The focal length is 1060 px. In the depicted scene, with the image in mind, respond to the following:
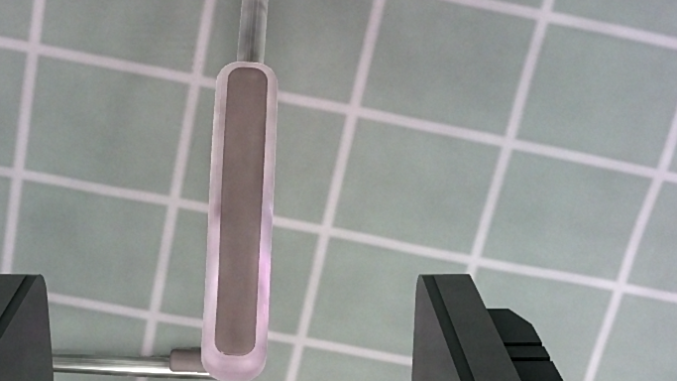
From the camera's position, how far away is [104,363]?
32.7cm

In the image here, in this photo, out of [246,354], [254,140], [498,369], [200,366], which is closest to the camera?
[498,369]

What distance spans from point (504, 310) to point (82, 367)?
0.213 meters

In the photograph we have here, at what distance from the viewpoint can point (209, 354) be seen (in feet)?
0.654

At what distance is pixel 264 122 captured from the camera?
0.226 meters

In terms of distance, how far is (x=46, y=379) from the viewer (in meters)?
0.146

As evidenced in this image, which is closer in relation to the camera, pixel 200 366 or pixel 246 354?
pixel 246 354

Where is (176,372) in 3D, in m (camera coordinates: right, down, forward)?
(-0.051, 0.057, 0.329)

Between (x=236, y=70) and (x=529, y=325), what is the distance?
4.44 inches

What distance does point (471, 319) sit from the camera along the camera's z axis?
0.131 meters

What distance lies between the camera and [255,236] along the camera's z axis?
212mm

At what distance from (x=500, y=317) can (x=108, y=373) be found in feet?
0.699

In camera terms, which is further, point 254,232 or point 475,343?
point 254,232

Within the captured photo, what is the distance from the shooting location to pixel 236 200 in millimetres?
216

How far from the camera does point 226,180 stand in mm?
218

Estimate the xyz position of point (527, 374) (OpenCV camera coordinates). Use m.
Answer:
(0.022, 0.022, 0.126)
